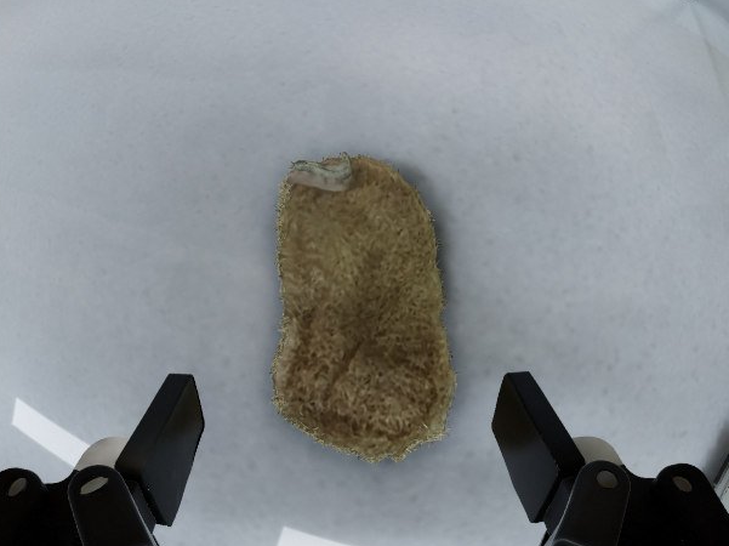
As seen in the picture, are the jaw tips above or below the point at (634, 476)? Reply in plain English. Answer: In the picture, the jaw tips are above the point at (634, 476).
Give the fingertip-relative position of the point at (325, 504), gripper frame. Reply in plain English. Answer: The gripper-frame move from the fingertips to the point at (325, 504) is 1.0 centimetres left, 8.7 centimetres down and 1.5 centimetres forward.
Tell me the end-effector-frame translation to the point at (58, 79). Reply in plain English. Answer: My fingers reach the point at (58, 79) once I move 21.0 centimetres left, 12.1 centimetres up and 16.0 centimetres forward.
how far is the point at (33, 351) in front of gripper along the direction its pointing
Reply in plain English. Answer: Counting only the direction the gripper points, the point at (33, 351) is ahead of the jaw tips by 5.5 centimetres.
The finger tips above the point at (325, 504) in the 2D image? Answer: Yes.
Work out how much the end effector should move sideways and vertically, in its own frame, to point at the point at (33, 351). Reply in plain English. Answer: Aligning the claw with the point at (33, 351) in the gripper frame takes 18.2 centimetres left and 3.8 centimetres down.
